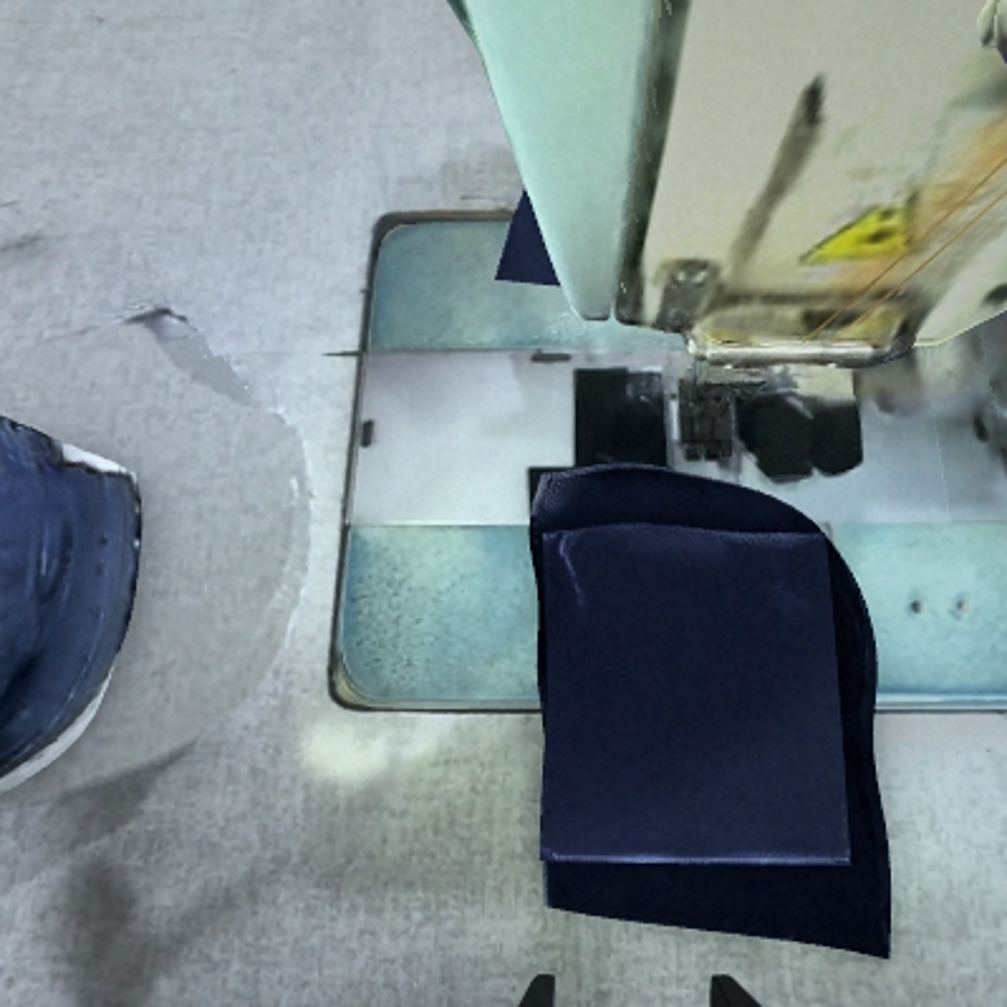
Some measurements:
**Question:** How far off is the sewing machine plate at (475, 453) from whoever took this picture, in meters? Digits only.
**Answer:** 0.184

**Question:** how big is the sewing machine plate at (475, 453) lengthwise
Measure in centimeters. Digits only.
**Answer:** 10.8

